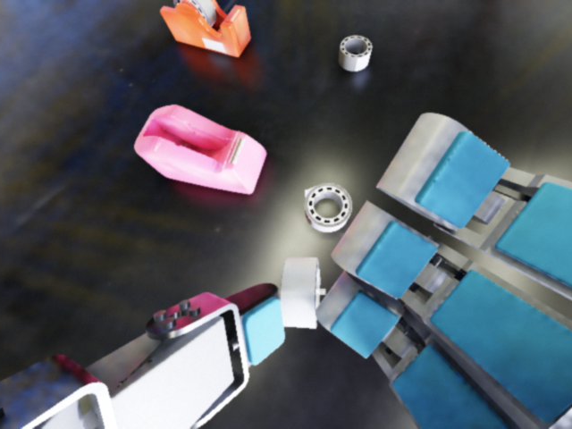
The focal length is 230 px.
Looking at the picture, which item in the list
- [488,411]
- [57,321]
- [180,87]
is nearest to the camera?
[488,411]

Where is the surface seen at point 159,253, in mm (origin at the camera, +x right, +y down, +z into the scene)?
(-111, 35, 213)

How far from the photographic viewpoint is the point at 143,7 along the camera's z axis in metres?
0.33

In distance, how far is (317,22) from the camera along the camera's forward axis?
0.29m

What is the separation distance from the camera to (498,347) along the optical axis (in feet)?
0.19

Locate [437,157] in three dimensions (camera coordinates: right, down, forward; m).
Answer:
(0.042, -0.015, 0.059)

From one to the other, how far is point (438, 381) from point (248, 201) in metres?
0.18

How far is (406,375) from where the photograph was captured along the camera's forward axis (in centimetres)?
8.1

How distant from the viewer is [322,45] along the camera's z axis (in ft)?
0.91

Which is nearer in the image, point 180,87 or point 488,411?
point 488,411

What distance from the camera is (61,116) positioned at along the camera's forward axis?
279mm

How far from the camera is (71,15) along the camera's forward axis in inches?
13.37

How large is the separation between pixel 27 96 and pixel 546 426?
18.93 inches

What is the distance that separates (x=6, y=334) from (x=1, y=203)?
0.422 ft

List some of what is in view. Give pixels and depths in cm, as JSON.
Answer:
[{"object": "pink tape dispenser", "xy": [178, 149], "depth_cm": 19.6}, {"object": "tape roll", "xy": [327, 192], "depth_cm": 19.9}, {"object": "white cylinder", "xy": [296, 307], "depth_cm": 10.4}, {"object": "orange tape dispenser", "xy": [240, 26], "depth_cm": 26.4}]

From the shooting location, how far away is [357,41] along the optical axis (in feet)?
0.83

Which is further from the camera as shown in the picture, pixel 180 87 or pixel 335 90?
pixel 180 87

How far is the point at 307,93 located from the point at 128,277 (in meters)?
0.25
